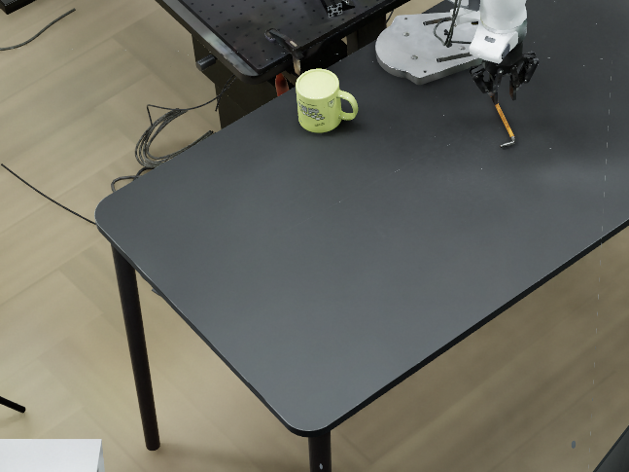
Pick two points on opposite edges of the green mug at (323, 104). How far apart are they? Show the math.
Actual span ≈ 12.6 cm
Edge pixels: (306, 71), (335, 127)
Span in pixels = √((335 - 306)² + (127 - 71)²) = 63 px
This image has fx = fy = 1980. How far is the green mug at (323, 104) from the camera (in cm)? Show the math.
Distance = focal length · actual span / span in pixels = 1980 · 12.6 / 63 = 396.0 cm
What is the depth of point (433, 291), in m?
3.621
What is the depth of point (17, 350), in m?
4.470
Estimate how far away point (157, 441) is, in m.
4.270
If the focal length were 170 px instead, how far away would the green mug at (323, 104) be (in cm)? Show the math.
Distance = focal length · actual span / span in pixels = 170 · 12.6 / 63 = 34.0 cm
